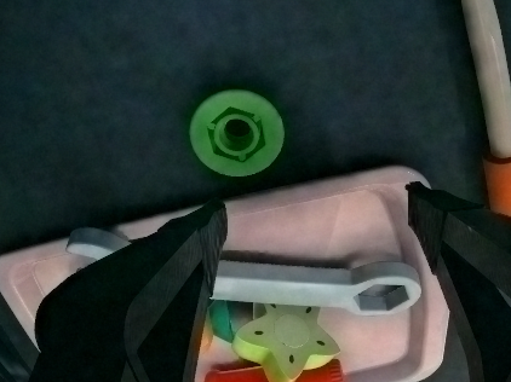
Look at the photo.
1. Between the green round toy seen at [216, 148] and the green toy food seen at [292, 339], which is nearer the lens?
the green round toy
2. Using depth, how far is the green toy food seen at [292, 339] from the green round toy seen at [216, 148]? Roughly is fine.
4 in
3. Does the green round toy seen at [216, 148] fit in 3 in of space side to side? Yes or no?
yes
